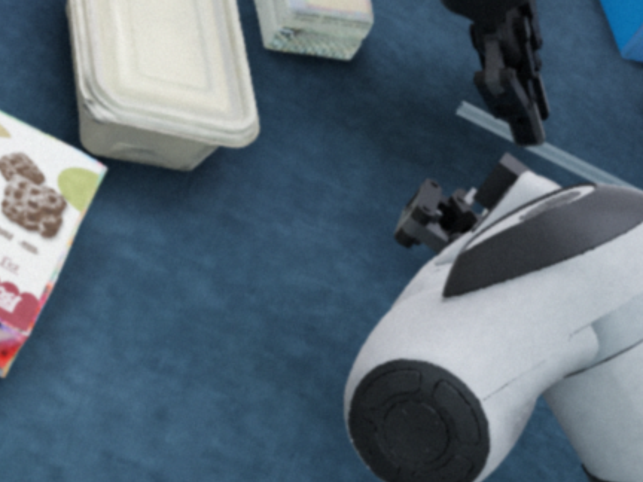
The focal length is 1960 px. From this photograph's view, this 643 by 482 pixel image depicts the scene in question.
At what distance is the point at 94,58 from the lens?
1.194m

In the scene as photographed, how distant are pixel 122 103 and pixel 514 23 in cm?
30.7

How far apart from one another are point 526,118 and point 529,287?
1.640ft

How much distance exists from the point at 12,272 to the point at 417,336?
285 mm

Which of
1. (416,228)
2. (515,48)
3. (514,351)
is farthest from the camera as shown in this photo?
(515,48)

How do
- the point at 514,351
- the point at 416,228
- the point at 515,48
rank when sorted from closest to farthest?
the point at 514,351 < the point at 416,228 < the point at 515,48

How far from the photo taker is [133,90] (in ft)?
3.929

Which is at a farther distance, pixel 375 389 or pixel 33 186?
pixel 33 186

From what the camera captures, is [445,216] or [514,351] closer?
[514,351]

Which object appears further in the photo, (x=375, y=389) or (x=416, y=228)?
(x=416, y=228)

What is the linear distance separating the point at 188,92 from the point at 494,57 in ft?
0.750

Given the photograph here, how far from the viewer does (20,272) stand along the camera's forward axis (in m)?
1.090

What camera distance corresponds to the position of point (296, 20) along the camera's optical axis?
136.0cm

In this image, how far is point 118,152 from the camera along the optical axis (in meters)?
1.234

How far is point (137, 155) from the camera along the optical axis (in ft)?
4.074

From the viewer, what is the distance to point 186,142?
1230mm

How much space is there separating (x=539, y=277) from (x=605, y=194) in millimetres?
53

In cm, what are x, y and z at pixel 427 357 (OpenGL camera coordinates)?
(4.8, -5.3, -88.9)

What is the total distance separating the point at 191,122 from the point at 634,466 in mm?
408

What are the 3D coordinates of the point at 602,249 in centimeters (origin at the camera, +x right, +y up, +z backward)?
(12.7, -0.4, -89.3)

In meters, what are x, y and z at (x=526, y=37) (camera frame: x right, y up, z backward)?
(0.140, 0.139, -1.347)

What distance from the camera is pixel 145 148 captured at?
4.044ft

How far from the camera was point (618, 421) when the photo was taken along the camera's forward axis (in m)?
0.906
